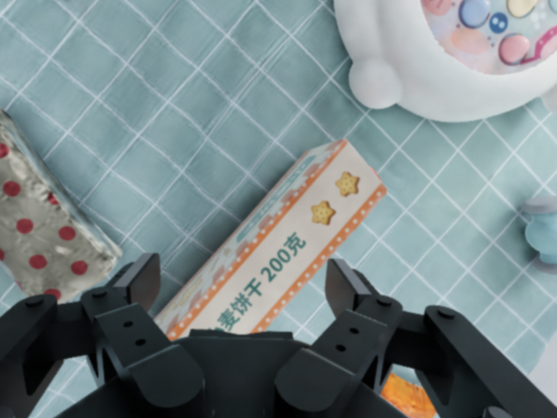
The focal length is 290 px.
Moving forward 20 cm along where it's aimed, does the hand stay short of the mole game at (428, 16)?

nope

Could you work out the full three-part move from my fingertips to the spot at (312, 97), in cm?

About 6 cm right, 10 cm up and 14 cm forward.

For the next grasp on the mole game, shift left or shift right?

Right for the mole game.

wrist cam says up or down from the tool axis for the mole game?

Up from the camera's view.

